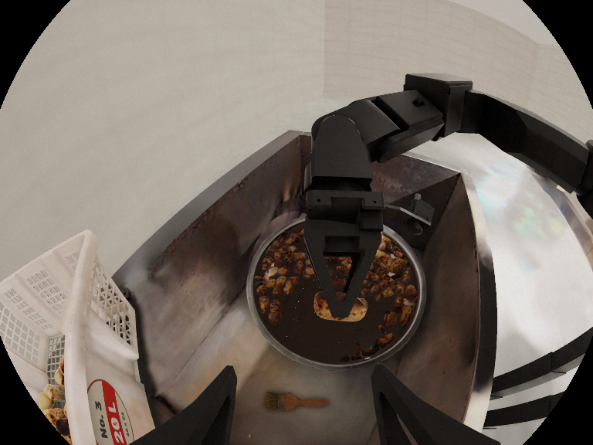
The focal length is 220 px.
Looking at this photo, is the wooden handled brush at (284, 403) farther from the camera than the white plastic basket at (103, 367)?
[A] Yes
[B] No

A

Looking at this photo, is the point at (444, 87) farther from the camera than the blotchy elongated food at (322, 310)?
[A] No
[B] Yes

B

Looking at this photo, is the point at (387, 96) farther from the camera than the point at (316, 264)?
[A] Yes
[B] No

A

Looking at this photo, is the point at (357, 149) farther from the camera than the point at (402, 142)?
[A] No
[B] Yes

A

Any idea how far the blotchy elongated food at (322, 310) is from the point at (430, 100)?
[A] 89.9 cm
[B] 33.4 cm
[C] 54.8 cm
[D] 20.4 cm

B

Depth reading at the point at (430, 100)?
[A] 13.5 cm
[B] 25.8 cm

B

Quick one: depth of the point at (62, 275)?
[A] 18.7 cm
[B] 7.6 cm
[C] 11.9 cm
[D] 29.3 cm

A

